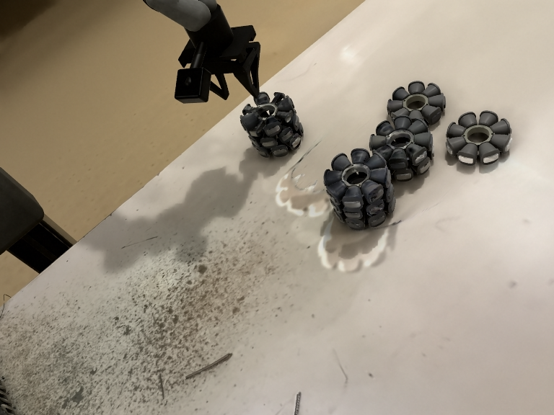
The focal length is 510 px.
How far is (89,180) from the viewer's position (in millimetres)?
2366

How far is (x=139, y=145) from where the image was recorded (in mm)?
2398

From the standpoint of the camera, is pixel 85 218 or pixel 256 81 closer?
pixel 256 81

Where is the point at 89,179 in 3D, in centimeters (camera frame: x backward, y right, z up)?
(-236.9, -87.5, 13.0)

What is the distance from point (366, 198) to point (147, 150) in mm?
1866

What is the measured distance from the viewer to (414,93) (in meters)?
0.794

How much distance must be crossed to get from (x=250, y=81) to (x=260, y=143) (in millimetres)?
130

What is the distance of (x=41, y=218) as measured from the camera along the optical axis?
1.007 m

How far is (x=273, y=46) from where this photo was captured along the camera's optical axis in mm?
2524

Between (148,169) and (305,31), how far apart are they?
1.032 metres

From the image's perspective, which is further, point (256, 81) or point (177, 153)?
point (177, 153)

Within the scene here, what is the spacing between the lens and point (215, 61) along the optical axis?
2.289 feet

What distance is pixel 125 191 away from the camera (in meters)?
2.239

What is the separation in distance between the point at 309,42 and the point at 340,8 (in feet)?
0.887

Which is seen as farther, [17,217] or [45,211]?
[45,211]

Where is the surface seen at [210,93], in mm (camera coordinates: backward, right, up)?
(-2461, -321, 556)

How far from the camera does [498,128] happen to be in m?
0.701

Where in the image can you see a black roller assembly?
(353,202)
